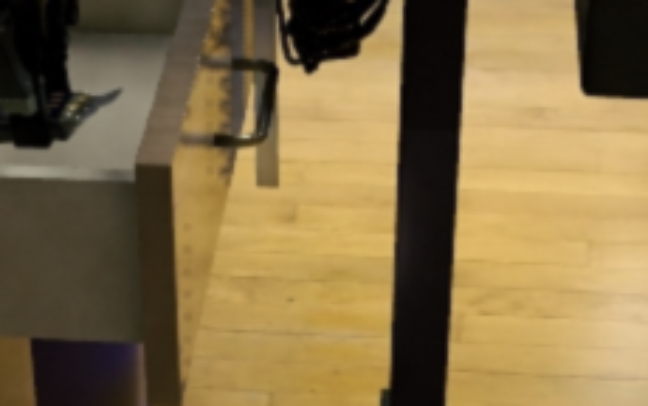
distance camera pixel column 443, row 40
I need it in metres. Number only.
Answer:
1.44
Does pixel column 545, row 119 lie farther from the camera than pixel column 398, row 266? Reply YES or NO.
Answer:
YES.
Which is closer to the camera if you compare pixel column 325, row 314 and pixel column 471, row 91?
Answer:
pixel column 325, row 314
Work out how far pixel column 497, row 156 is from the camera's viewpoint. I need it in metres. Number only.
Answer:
2.68
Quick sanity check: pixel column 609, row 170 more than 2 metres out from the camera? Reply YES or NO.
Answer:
YES.
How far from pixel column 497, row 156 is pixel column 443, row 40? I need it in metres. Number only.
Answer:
1.24
